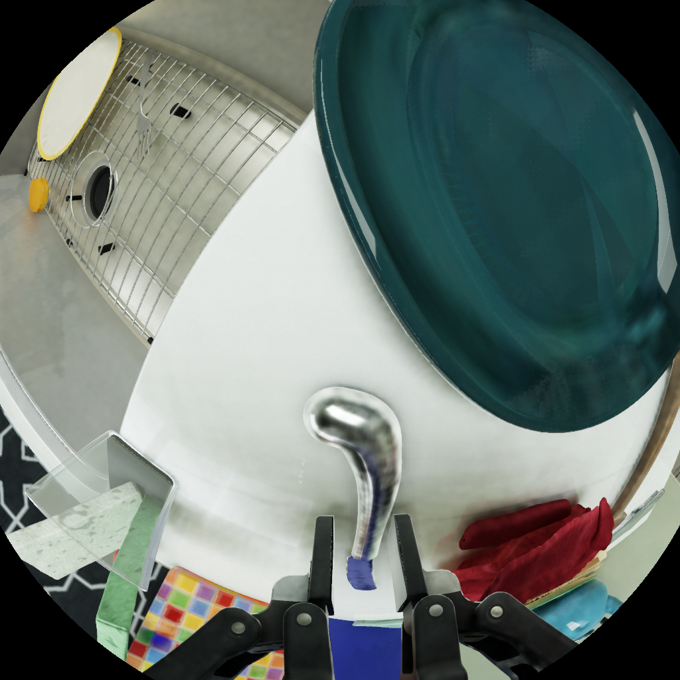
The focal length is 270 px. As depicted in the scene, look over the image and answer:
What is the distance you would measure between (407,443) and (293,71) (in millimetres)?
260

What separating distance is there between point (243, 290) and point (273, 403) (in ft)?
0.120

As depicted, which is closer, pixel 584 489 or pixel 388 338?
pixel 388 338

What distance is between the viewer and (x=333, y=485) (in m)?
0.097

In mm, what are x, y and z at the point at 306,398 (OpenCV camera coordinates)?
(-10, 18, 79)

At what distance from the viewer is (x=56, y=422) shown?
172 mm

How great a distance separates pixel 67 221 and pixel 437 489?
671 millimetres

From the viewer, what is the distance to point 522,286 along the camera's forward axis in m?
0.052

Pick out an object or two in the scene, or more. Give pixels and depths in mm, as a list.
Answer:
- red cloth (518, 572): 65 mm
- sink rack (176, 109): 196 mm
- metal utensil (349, 411): 65 mm
- clear plastic tub (109, 487): 74 mm
- fork (147, 125): 198 mm

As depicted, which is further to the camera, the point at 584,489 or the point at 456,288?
the point at 584,489

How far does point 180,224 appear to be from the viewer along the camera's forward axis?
260mm

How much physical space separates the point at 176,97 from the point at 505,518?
0.554 meters

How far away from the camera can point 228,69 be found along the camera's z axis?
0.195 metres

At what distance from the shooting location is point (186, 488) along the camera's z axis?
0.112 m

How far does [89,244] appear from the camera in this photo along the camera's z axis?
305 mm

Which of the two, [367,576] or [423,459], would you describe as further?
[367,576]

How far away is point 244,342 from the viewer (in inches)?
2.89

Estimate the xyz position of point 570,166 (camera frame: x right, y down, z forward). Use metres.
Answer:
(0.059, -0.044, 0.039)
